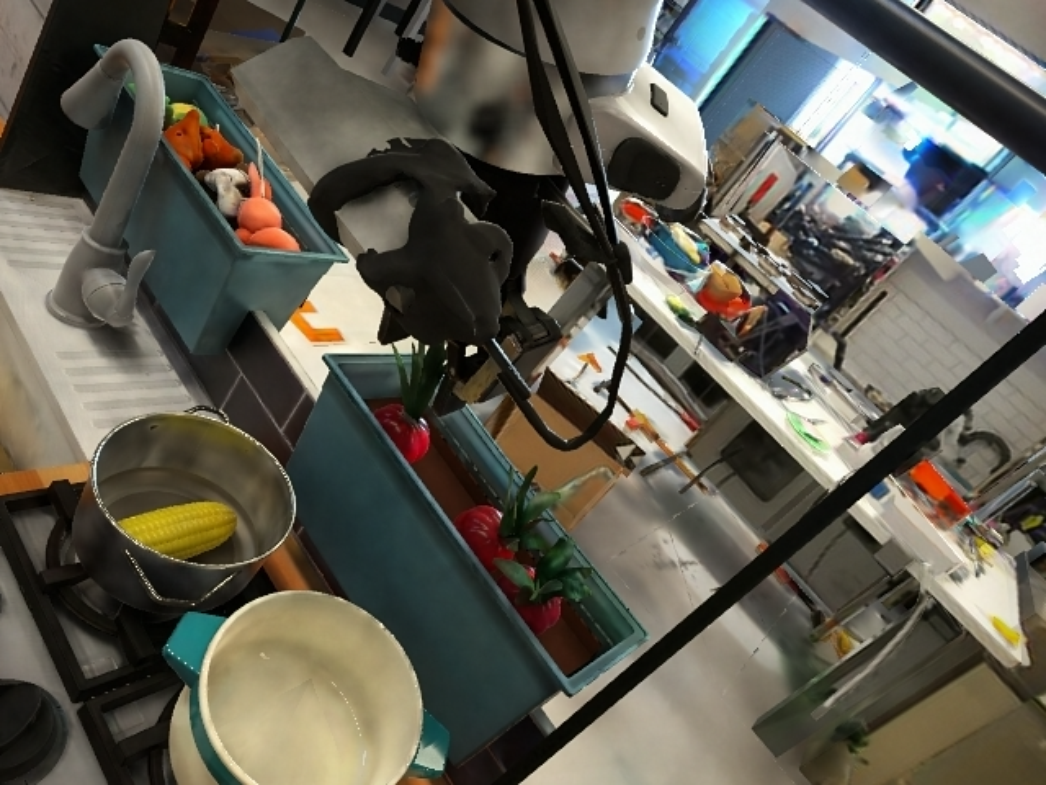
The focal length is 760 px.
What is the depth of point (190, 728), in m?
0.374
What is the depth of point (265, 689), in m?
0.450
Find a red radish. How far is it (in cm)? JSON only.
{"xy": [548, 574], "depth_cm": 42.9}
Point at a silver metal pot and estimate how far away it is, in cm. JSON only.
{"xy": [249, 478], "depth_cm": 52.1}
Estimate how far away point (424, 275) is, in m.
0.252
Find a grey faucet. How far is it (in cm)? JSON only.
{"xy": [71, 277], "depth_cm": 60.6}
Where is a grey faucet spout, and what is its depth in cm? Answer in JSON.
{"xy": [85, 95], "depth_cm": 59.8}
